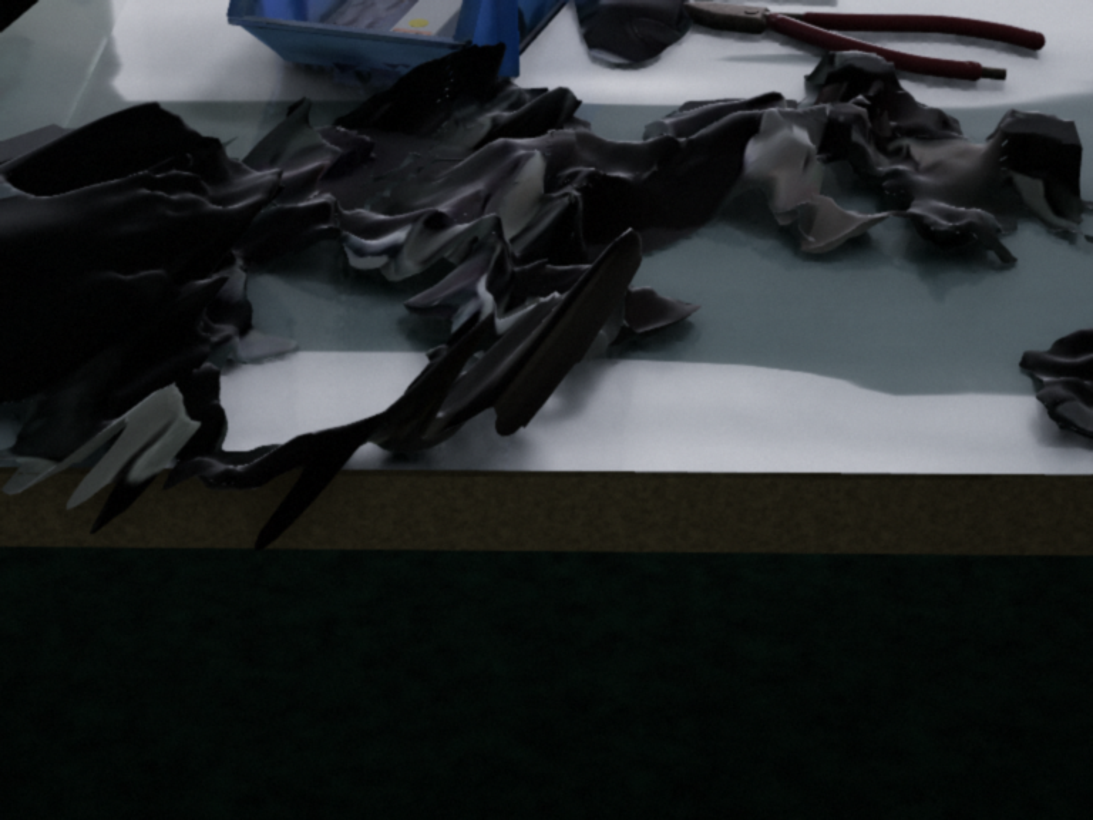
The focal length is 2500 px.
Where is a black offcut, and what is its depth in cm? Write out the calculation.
Position in the image: (1055, 195)
Edge pixels: (1009, 189), (1081, 154)
Span in the image = √((1081 − 1009)² + (189 − 154)²) = 80 px
Actual span ≈ 3.1 cm
Depth = focal length × actual span ÷ span in the image = 2500 × 3.1 ÷ 80 = 96.9 cm
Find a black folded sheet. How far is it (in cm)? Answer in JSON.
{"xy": [77, 256], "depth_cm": 90.1}
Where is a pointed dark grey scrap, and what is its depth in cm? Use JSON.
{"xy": [560, 328], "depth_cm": 82.8}
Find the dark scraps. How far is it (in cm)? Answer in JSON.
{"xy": [846, 69], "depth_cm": 106.2}
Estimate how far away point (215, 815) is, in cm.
184.6
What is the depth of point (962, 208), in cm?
97.9
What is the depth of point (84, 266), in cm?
89.8
